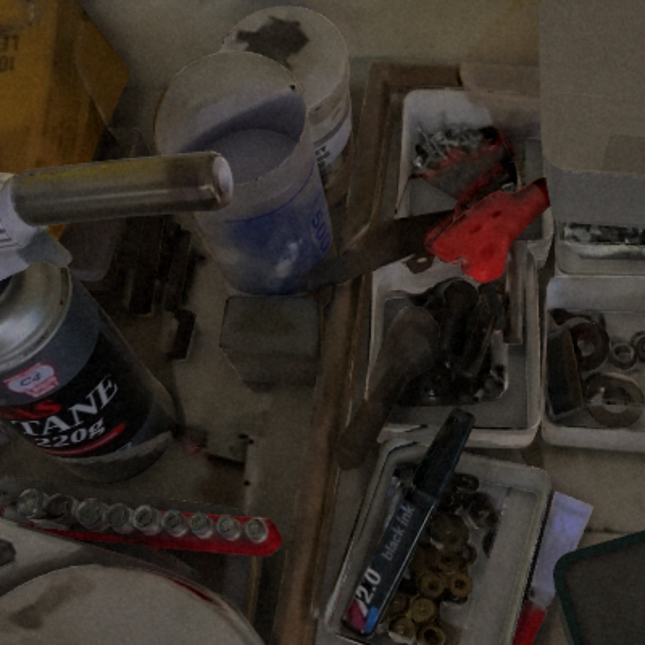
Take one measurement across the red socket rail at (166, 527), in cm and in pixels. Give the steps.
Actual size ≈ 14.0 cm
Opposite edges: (3, 507), (283, 542)
Apparent size = √((283 − 3)² + (542 − 507)²) = 282 px
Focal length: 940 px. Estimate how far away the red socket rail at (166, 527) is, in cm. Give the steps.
Distance = focal length × actual size / apparent size = 940 × 14.0 / 282 = 46.7 cm
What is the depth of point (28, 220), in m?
0.34
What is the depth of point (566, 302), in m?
0.55
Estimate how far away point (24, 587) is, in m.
0.41
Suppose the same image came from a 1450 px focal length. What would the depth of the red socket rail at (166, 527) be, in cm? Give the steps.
Distance = focal length × actual size / apparent size = 1450 × 14.0 / 282 = 72.0 cm
